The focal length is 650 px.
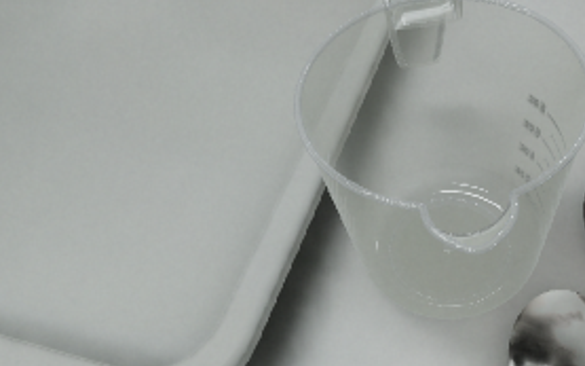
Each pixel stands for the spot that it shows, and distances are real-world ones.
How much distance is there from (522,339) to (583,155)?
91 millimetres

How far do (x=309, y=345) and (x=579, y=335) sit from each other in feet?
0.303

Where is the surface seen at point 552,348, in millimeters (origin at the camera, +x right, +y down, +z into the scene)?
(84, 54, 199)

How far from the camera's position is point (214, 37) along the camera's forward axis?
339mm

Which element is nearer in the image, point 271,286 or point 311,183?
point 271,286

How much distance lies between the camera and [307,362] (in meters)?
0.227

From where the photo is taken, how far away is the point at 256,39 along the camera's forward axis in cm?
33.2

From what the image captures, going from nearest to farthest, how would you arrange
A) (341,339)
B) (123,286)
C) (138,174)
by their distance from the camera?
1. (341,339)
2. (123,286)
3. (138,174)

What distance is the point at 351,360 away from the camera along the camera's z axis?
223mm

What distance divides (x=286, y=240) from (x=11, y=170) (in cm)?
14.5

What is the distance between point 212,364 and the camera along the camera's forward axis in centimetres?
20.0

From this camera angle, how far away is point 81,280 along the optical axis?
263mm

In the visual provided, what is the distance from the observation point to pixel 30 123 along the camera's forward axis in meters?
0.324

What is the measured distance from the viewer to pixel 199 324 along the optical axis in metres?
0.241

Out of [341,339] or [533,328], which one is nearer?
[533,328]

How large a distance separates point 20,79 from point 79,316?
0.473 feet

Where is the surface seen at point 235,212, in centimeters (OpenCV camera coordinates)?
(-2.1, 1.2, 26.8)
